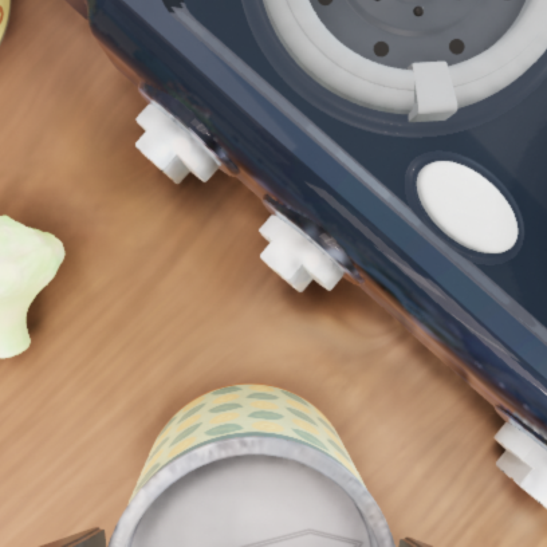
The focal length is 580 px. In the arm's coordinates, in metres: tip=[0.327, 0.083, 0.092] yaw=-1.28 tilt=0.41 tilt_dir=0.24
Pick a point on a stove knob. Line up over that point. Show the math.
Stove knob: pixel (287, 252)
Spot straight below the gripper: (249, 494)
Gap right in the image: about 0.008 m
Gap up in the image: about 0.075 m
Image right, in the arm's axes = (cos(yaw), sin(yaw)) = (cos(-1.28), sin(-1.28)) = (0.287, -0.958)
Image up, in the arm's axes = (-sin(yaw), cos(yaw)) = (0.958, 0.287)
Move = gap right * image right + gap up * image up = 0.008 * (0.287, -0.958) + 0.075 * (0.958, 0.287) = (0.074, 0.014) m
Goal = tip + move = (0.327, 0.083) + (0.074, 0.014) = (0.401, 0.097) m
Length of the move = sqrt(0.074^2 + 0.014^2) = 0.075 m
Lined up before moving (within 0.02 m)? 0.075 >= 0.02, so no
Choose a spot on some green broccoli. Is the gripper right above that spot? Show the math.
Green broccoli: pixel (6, 255)
Spot straight below the gripper: (249, 494)
Gap right in the image: about -0.068 m
Gap up in the image: about 0.072 m
Image right, in the arm's axes = (cos(yaw), sin(yaw)) = (cos(-1.28), sin(-1.28)) = (0.287, -0.958)
Image up, in the arm's axes = (-sin(yaw), cos(yaw)) = (0.958, 0.287)
Move = gap right * image right + gap up * image up = -0.068 * (0.287, -0.958) + 0.072 * (0.958, 0.287) = (0.049, 0.086) m
Goal = tip + move = (0.327, 0.083) + (0.049, 0.086) = (0.376, 0.169) m
Length of the move = sqrt(0.049^2 + 0.086^2) = 0.099 m
Lined up (within 0.02 m)? 0.099 >= 0.02, so no
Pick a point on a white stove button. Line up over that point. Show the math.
White stove button: pixel (445, 203)
Spot straight below the gripper: (249, 494)
Gap right in the image: about 0.046 m
Gap up in the image: about 0.088 m
Image right, in the arm's axes = (cos(yaw), sin(yaw)) = (cos(-1.28), sin(-1.28)) = (0.287, -0.958)
Image up, in the arm's axes = (-sin(yaw), cos(yaw)) = (0.958, 0.287)
Move = gap right * image right + gap up * image up = 0.046 * (0.287, -0.958) + 0.088 * (0.958, 0.287) = (0.098, -0.019) m
Goal = tip + move = (0.327, 0.083) + (0.098, -0.019) = (0.425, 0.064) m
Length of the move = sqrt(0.098^2 + (-0.019)^2) = 0.100 m
Lined up before moving (within 0.02 m)? 0.100 >= 0.02, so no
